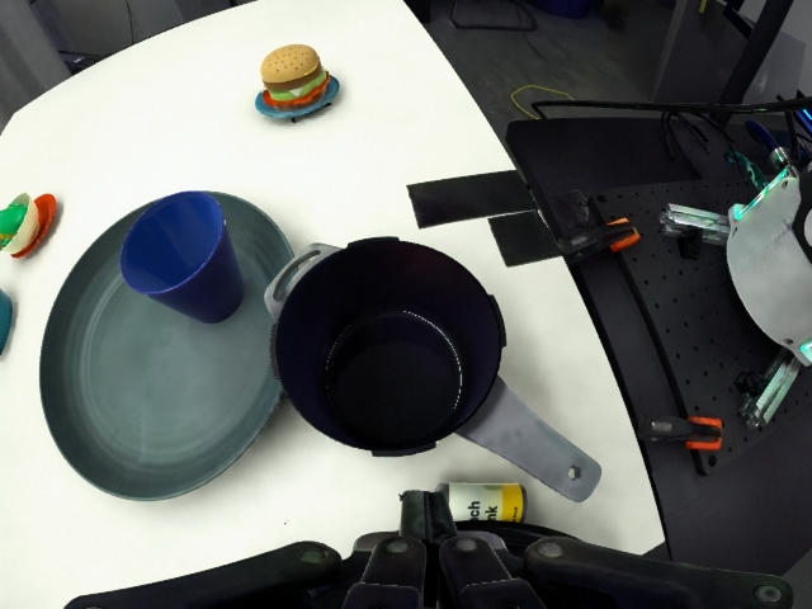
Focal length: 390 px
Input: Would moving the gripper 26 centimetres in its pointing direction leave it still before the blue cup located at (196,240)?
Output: no
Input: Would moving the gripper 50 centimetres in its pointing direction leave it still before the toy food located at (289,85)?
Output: no
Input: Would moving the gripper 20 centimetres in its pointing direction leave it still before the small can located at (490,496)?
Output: no
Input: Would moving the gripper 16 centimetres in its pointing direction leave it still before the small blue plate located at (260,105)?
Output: yes
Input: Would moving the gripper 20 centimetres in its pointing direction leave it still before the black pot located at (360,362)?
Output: no
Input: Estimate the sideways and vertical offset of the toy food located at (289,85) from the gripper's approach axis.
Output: 12.6 centimetres left and 32.1 centimetres up
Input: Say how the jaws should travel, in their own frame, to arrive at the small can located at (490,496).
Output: 4.3 centimetres right, 3.0 centimetres down and 9.1 centimetres forward
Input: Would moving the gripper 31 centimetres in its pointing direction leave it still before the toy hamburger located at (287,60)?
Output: no
